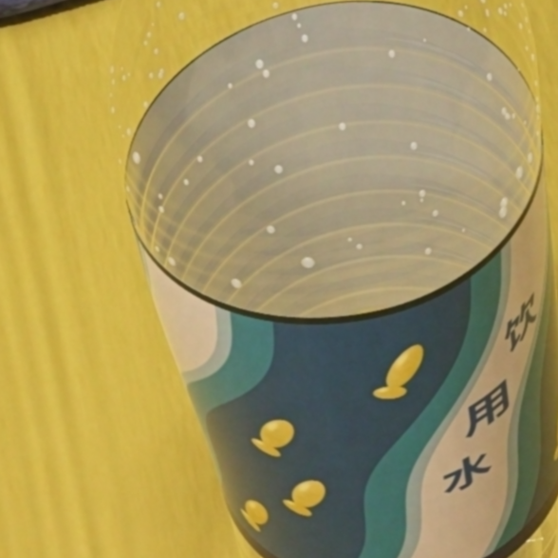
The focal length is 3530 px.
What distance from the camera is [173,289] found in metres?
0.54

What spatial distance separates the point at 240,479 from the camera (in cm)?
58.6

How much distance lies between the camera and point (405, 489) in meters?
0.57

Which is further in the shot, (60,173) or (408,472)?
(60,173)

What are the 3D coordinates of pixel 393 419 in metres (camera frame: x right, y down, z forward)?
(0.018, 0.022, 0.553)

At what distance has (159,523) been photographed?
661 mm

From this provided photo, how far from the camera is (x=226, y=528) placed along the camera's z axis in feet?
2.16

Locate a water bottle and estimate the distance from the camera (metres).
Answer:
(251, 173), 0.504 metres

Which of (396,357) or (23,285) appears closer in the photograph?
(396,357)

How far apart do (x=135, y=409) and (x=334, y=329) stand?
0.15 metres

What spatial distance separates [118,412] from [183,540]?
3.3cm

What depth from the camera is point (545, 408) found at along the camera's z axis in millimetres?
582

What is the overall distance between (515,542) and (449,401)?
5.4 cm

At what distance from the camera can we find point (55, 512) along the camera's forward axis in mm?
666

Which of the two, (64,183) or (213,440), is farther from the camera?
(64,183)

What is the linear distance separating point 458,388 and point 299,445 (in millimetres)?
28

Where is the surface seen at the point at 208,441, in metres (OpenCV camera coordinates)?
(-0.012, 0.027, 0.591)

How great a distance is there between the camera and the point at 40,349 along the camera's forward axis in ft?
2.26
